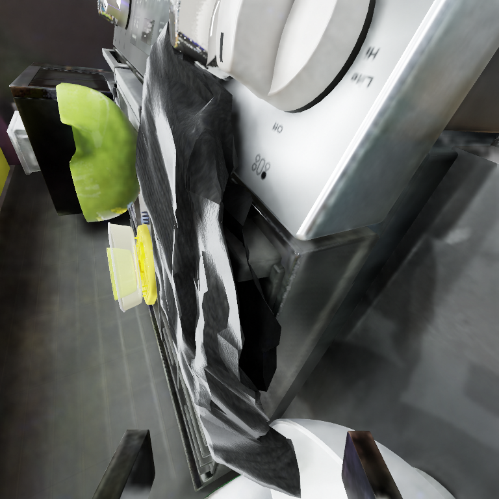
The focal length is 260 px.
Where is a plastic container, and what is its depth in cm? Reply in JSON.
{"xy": [133, 290], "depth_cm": 45.6}
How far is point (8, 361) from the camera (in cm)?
57.8
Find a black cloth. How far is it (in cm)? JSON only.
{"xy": [178, 109], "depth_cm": 13.9}
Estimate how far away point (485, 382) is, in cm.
12.6
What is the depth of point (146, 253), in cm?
47.4
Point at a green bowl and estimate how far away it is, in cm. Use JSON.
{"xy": [107, 169], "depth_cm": 31.9}
